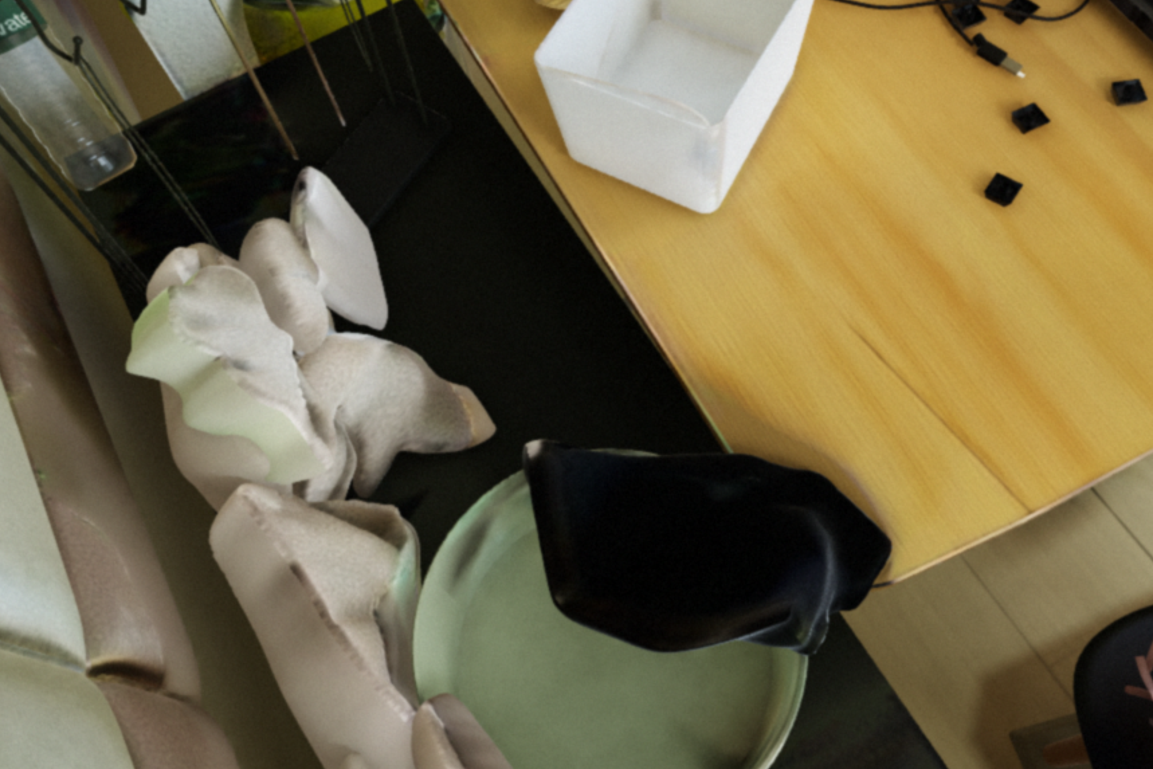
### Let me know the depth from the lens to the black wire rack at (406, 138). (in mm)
749 millimetres

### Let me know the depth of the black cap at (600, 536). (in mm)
494 millimetres

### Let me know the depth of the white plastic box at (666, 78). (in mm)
665 millimetres

